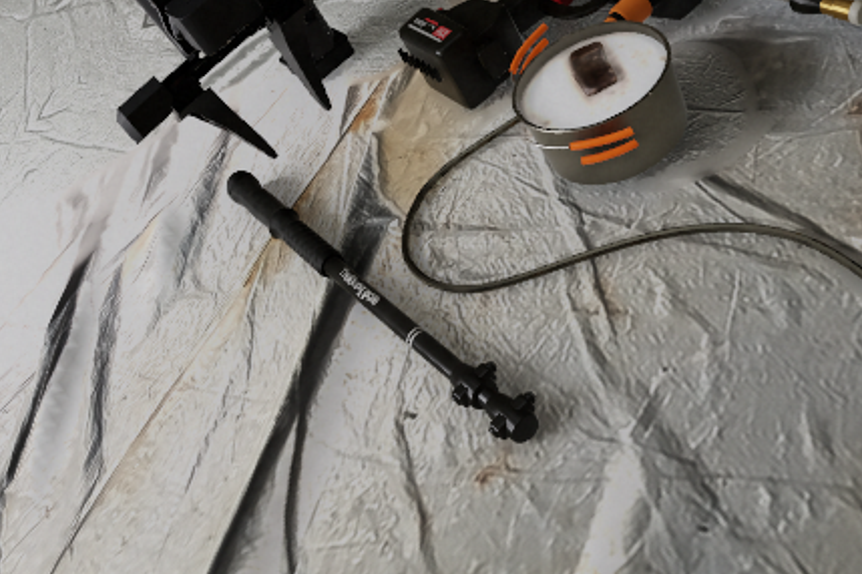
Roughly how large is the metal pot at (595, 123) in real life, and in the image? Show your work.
Real size ≈ 12.8 cm
Edges: (512, 107), (682, 98)
Apparent size = √((682 − 512)² + (107 − 98)²) = 170 px
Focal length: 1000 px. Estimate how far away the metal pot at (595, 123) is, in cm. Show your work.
Distance from the camera = focal length × real size ÷ apparent size = 1000 × 12.8 ÷ 170 = 75.3 cm
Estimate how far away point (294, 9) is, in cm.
67.3
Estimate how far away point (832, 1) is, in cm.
73.1
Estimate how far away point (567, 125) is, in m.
0.721
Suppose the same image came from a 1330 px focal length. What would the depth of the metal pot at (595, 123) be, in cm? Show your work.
Distance from the camera = focal length × real size ÷ apparent size = 1330 × 12.8 ÷ 170 = 100.1 cm
